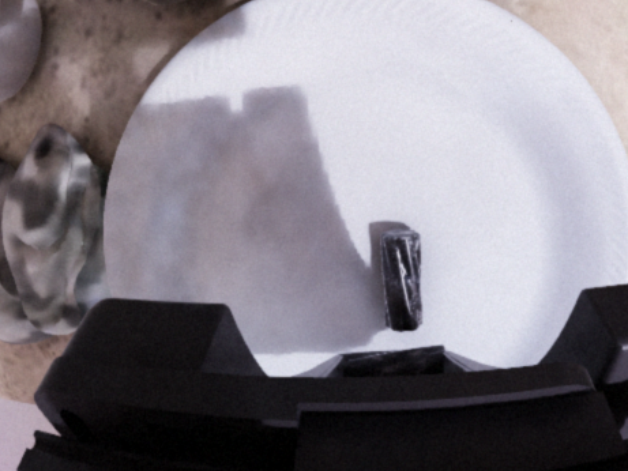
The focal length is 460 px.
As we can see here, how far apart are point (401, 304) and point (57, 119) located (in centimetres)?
18.9

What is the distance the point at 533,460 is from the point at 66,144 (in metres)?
0.22

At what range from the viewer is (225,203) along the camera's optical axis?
0.619 feet

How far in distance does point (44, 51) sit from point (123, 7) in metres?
0.06

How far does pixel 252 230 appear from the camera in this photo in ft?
0.62

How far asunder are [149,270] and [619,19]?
0.22 meters

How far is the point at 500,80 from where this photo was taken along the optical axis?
0.15m

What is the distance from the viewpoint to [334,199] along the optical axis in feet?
0.59

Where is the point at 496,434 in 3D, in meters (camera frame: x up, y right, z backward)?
(-0.018, 0.015, -0.036)

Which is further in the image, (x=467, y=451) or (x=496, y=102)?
(x=496, y=102)

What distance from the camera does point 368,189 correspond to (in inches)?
7.02

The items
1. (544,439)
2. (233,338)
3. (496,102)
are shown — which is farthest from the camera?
(496,102)

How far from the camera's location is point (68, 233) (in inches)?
7.72

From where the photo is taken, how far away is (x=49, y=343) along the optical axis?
9.66 inches

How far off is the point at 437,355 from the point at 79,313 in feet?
0.57

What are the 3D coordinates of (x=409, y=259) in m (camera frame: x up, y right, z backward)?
(-0.009, 0.035, -0.167)

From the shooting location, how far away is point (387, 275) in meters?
0.17

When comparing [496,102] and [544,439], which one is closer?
[544,439]

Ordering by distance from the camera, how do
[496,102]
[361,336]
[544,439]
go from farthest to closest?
[361,336] > [496,102] > [544,439]

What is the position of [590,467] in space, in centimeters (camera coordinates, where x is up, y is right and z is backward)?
(-2.1, 2.3, -3.2)

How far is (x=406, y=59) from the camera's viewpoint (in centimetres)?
16.0

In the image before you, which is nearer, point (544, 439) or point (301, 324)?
point (544, 439)

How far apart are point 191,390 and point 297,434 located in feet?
0.04
